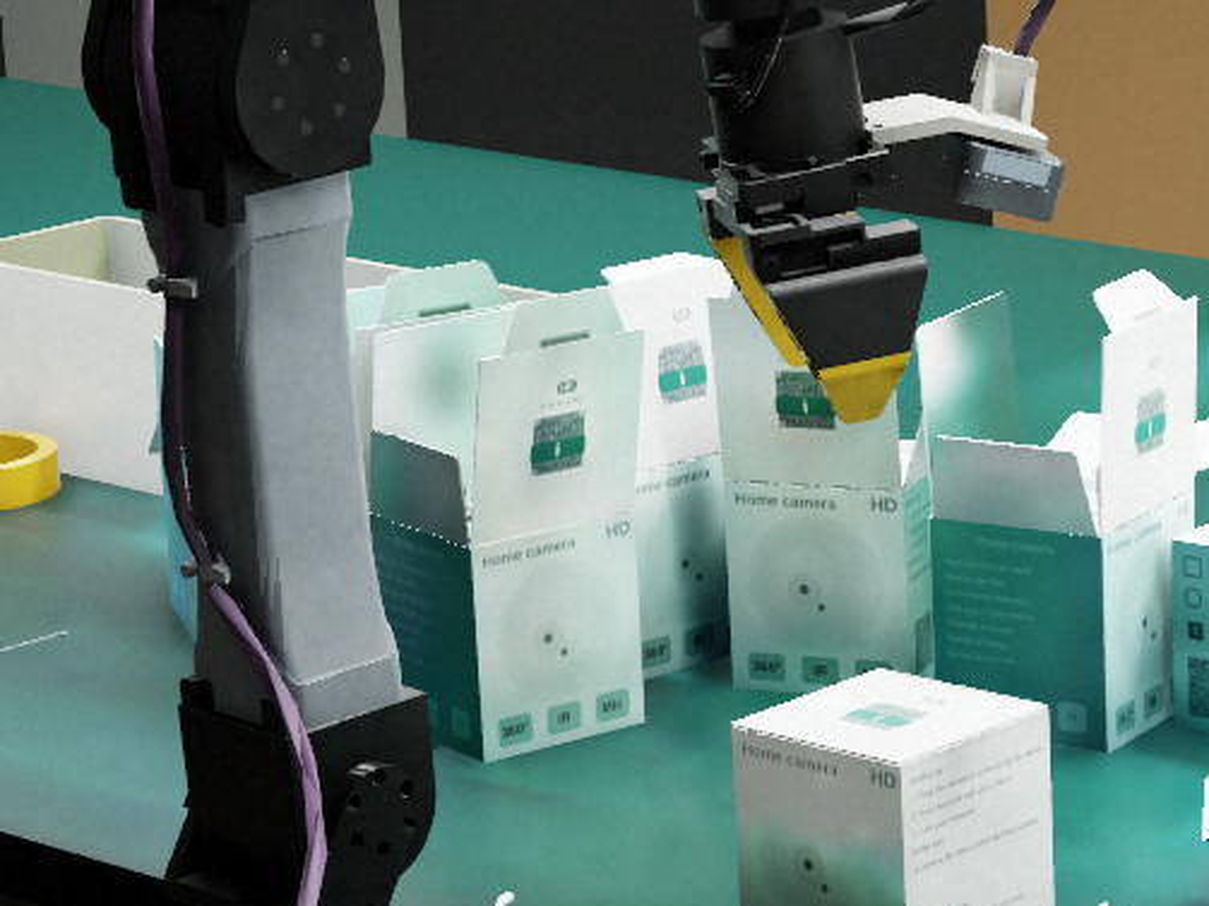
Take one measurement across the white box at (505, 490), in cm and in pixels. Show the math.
True size ≈ 20.5 cm
Edges: (505, 308), (505, 757)
Apparent size = 757 - 308 = 449 px
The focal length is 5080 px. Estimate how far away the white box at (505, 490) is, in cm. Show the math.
Depth = focal length * true size / apparent size = 5080 * 20.5 / 449 = 231.9 cm
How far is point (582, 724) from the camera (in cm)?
226.6
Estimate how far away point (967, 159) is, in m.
1.918
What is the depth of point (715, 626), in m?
2.373
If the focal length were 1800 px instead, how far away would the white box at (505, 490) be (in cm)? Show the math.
Depth = focal length * true size / apparent size = 1800 * 20.5 / 449 = 82.2 cm
